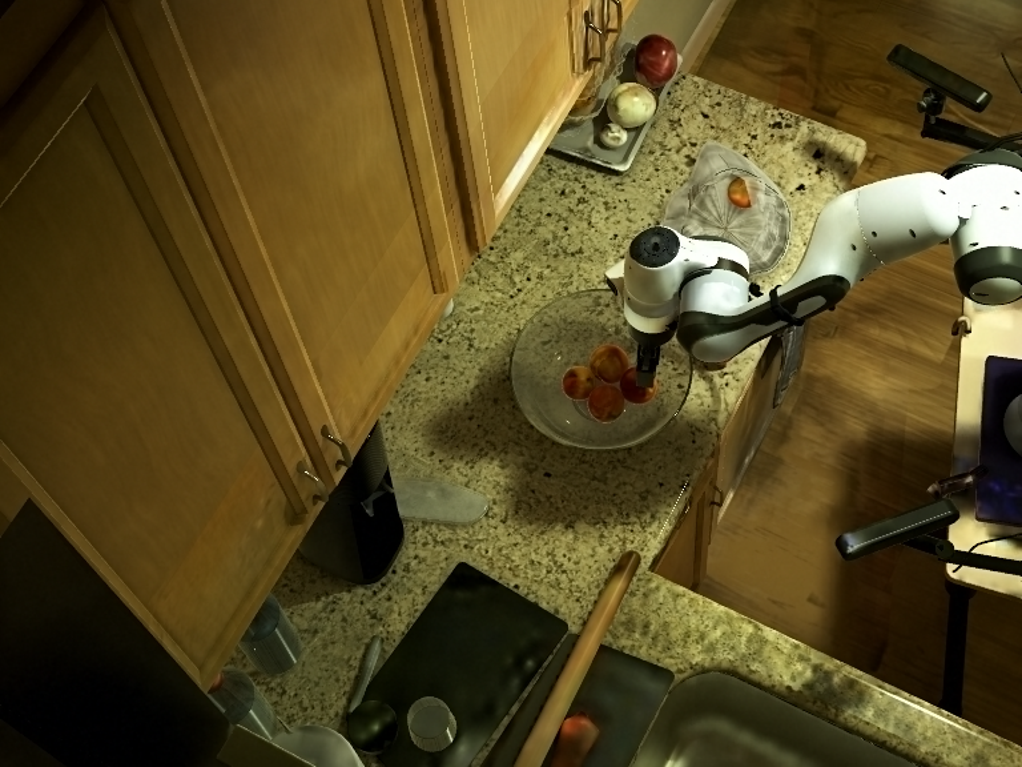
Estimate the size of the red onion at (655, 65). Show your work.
Actual span: about 9.6 cm
Endpoints: (655, 33), (655, 87)
Apparent span = 87 - 33 = 54 px
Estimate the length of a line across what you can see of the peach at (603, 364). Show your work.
Actual span: about 6.5 cm
Endpoints: (589, 364), (629, 364)
Apparent span = 629 - 589 = 40 px
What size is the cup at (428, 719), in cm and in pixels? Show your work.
Actual span: about 8.7 cm
Endpoints: (418, 699), (443, 748)
Apparent span = sqrt((443 - 418)^2 + (748 - 699)^2) = 55 px
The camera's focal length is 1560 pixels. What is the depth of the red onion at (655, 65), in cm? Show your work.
Distance from the camera = focal length * actual span / apparent span = 1560 * 9.6 / 54 = 277.3 cm
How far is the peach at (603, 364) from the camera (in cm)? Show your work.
Distance from the camera = focal length * actual span / apparent span = 1560 * 6.5 / 40 = 253.5 cm
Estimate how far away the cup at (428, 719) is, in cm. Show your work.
Distance from the camera = focal length * actual span / apparent span = 1560 * 8.7 / 55 = 246.8 cm
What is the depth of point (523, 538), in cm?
252.2
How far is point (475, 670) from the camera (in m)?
2.42
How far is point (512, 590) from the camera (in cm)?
248.4
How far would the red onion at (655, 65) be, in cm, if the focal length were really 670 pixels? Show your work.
Distance from the camera = focal length * actual span / apparent span = 670 * 9.6 / 54 = 119.1 cm
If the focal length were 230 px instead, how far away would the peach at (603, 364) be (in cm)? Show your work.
Distance from the camera = focal length * actual span / apparent span = 230 * 6.5 / 40 = 37.4 cm
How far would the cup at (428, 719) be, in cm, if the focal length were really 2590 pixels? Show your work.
Distance from the camera = focal length * actual span / apparent span = 2590 * 8.7 / 55 = 409.7 cm
